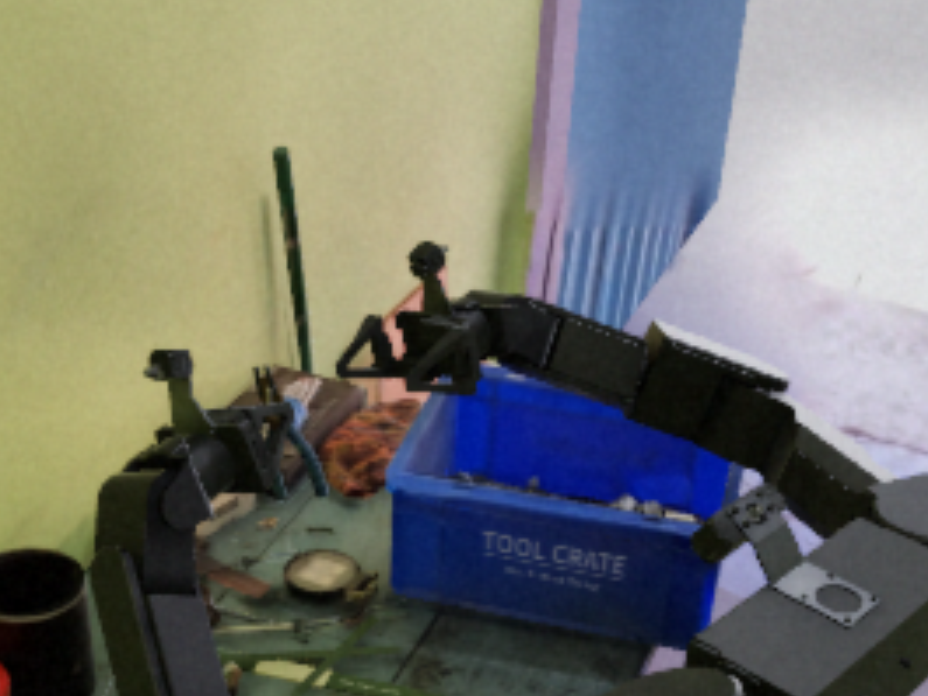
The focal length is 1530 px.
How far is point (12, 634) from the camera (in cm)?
153.1
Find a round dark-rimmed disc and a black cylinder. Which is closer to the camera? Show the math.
Round dark-rimmed disc: pixel (330, 589), depth ≈ 179.5 cm
Black cylinder: pixel (43, 627), depth ≈ 153.9 cm
Compare the depths: 153.9 < 179.5
Answer: black cylinder
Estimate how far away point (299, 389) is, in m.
2.09
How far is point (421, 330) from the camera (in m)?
1.54
